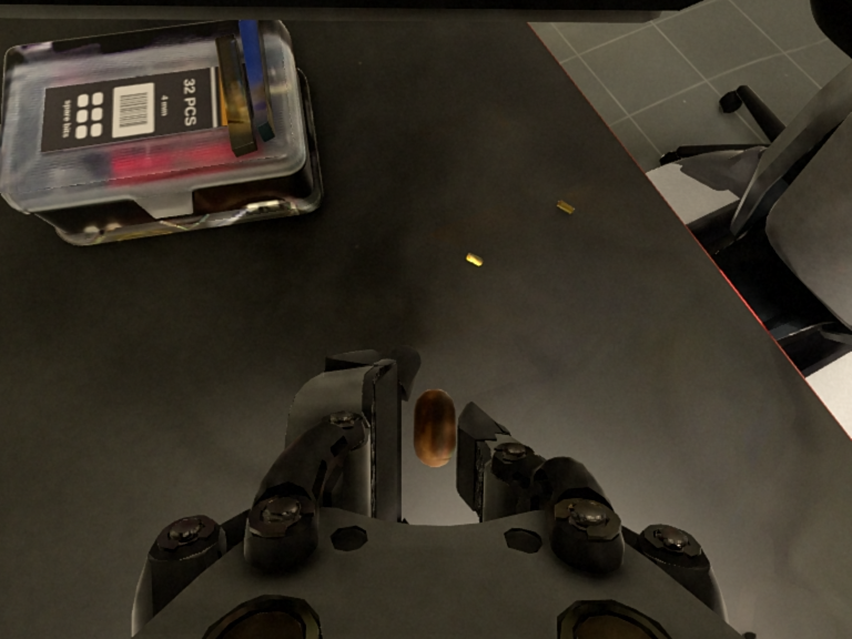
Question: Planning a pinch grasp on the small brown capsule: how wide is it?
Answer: About 0.014 m.

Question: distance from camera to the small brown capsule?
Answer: About 0.136 m.

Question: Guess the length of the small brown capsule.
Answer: About 0.025 m.

